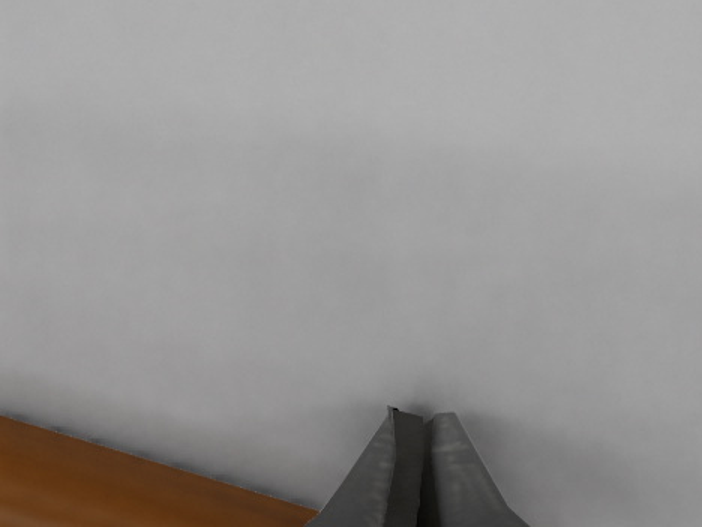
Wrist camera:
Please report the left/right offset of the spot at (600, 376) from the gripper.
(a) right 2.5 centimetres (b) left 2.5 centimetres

(a) right 2.5 centimetres

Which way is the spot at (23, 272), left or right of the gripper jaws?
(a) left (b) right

(a) left

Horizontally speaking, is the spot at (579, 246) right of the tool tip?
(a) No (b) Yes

(b) Yes

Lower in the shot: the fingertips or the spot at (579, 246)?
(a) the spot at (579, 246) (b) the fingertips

(b) the fingertips

